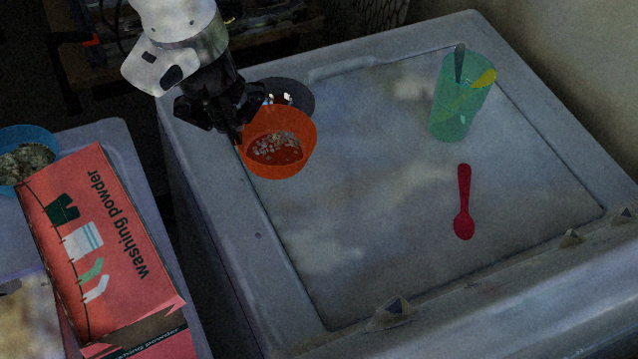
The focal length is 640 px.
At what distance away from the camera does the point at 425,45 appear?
1.246 metres

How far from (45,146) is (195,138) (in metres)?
0.233

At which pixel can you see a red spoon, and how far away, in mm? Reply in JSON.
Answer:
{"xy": [463, 221], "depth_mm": 989}

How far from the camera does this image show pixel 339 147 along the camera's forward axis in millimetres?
1064

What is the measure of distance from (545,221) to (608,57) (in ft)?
1.100

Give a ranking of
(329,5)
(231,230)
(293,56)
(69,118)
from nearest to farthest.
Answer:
(231,230) → (293,56) → (329,5) → (69,118)

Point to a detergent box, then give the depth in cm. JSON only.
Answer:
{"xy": [57, 204], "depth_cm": 69.1}

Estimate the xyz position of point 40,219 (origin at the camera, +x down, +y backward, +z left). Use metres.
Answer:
(0.043, -0.686, 0.299)

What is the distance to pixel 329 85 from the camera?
115.5 centimetres

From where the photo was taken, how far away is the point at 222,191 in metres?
0.999

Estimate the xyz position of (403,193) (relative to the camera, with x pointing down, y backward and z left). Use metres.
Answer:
(0.023, -1.015, -0.134)

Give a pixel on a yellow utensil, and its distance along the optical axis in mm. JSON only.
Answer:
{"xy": [480, 81], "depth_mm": 988}

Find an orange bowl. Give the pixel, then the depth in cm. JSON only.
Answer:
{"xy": [306, 133], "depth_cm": 94.7}

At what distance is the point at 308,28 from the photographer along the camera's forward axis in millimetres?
1550

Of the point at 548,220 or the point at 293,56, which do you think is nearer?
the point at 548,220

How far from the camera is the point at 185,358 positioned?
29.21 inches

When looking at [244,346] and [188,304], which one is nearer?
[188,304]

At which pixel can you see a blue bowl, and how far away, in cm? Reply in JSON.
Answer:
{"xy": [26, 136], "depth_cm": 99.9}

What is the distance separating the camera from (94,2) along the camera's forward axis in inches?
58.46

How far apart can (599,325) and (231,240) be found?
20.08 inches

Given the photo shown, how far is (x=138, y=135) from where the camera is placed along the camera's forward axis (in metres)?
2.232

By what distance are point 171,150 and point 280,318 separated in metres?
0.383

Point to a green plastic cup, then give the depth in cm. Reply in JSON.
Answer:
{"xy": [451, 129], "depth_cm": 105.5}
